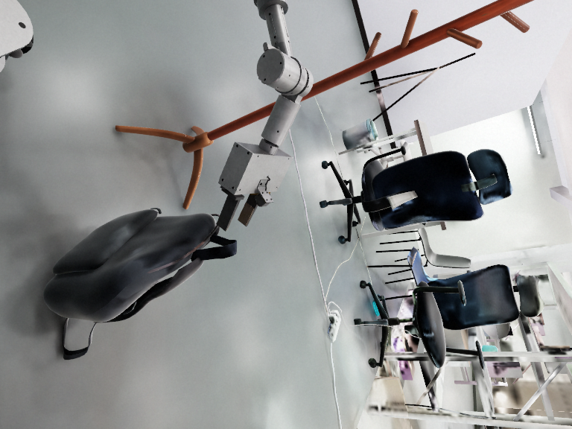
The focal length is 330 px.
Of the pair the white power strip at (335, 313) and the black backpack at (101, 281), the one farther out is the white power strip.
When the red-brown wooden coat rack at (421, 42) and pixel (186, 119) are compared by distance to the camera, the closer is the red-brown wooden coat rack at (421, 42).
The office chair at (435, 192) is at a depth of 7.0 ft.
Of pixel (316, 345) and pixel (154, 100), the one sitting further away is pixel (316, 345).
The distance from the camera to pixel (234, 296) is 4.8 ft.
